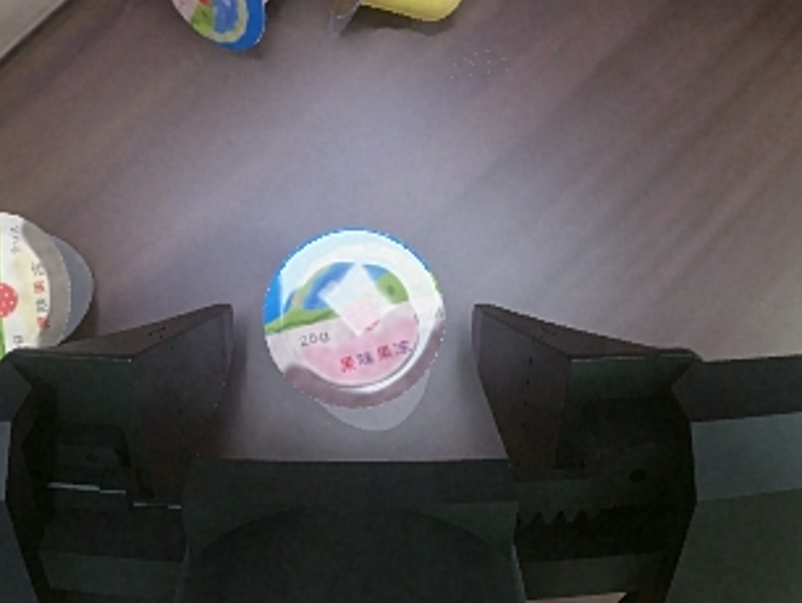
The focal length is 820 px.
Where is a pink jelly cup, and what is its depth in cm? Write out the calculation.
Position in the image: (342, 329)
Edge pixels: (315, 401), (397, 238)
Size in the image = √((397 - 315)² + (401 - 238)²) = 182 px
Physical size ≈ 5.0 cm
Distance from the camera = focal length × physical size / size in the image = 820 × 5.0 / 182 = 22.5 cm
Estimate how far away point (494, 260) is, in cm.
25.9
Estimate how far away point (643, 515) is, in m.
0.136
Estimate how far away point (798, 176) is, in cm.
26.4
